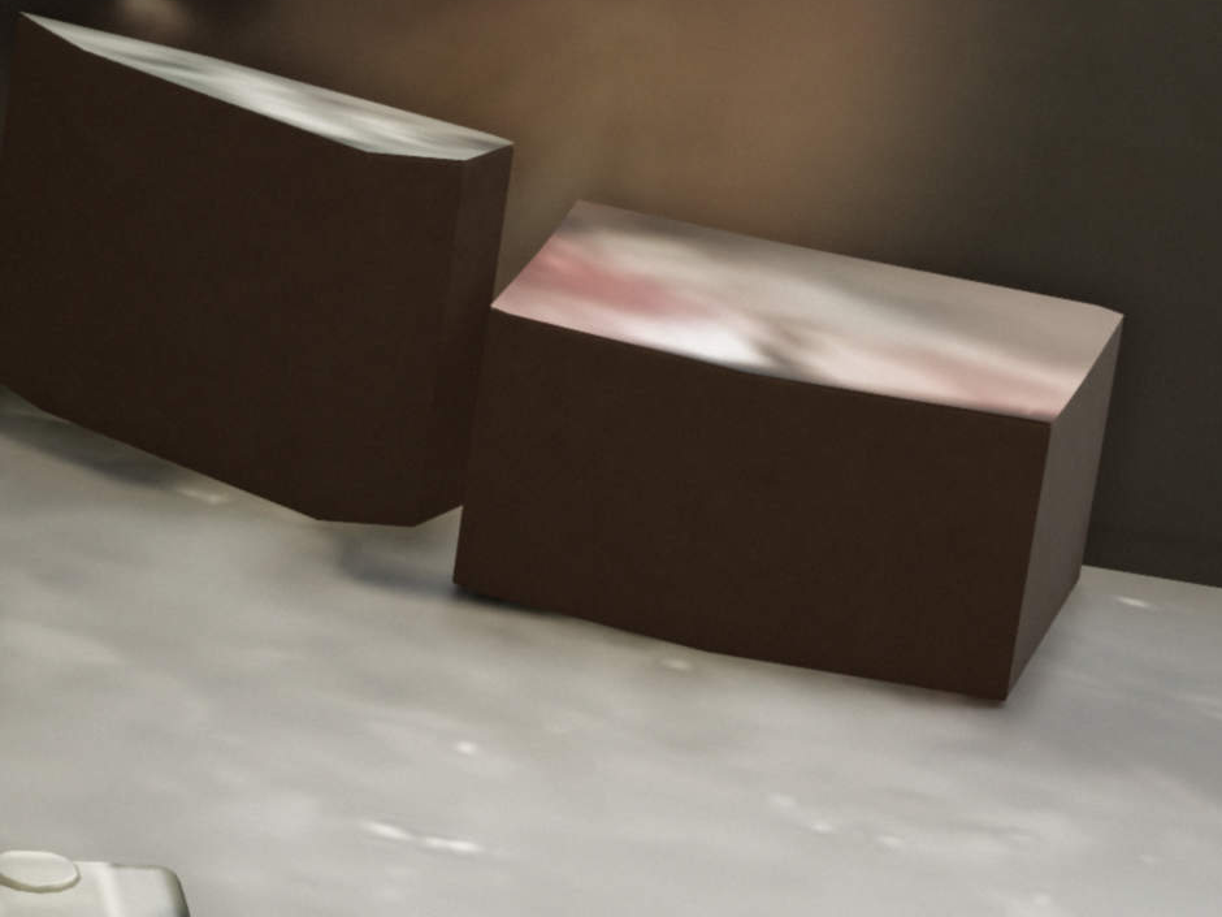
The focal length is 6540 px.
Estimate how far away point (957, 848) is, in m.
0.54
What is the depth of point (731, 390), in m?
0.57
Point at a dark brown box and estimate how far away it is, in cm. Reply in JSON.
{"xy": [254, 211], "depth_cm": 58.7}
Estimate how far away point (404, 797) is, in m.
0.54
